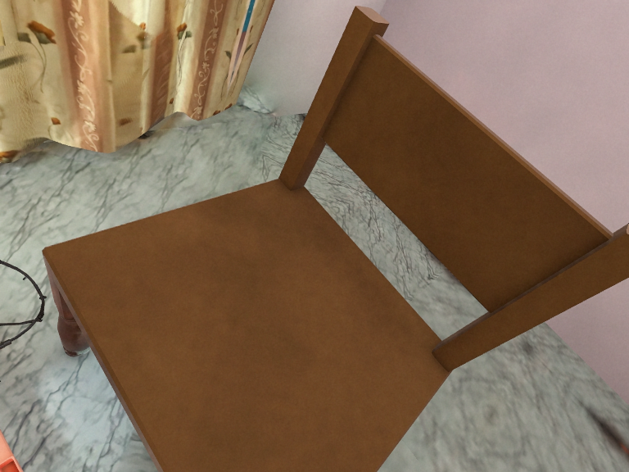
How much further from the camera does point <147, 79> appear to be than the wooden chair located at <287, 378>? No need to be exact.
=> 50 centimeters
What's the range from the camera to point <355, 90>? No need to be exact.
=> 69 centimeters
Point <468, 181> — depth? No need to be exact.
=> 60 centimeters
